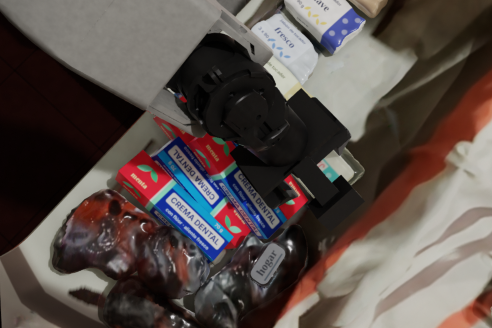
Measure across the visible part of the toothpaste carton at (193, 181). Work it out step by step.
True span: about 14.3 cm
Opposite edges: (164, 145), (241, 241)
Apparent span = sqrt((241 - 164)^2 + (241 - 145)^2) = 123 px
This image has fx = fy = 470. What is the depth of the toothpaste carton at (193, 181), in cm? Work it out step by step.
Depth = focal length * true span / apparent span = 470 * 14.3 / 123 = 54.6 cm
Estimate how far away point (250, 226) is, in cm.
55.8
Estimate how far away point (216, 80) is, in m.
0.331
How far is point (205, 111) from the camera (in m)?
0.343
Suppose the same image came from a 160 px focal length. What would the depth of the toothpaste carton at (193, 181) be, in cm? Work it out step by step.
Depth = focal length * true span / apparent span = 160 * 14.3 / 123 = 18.6 cm
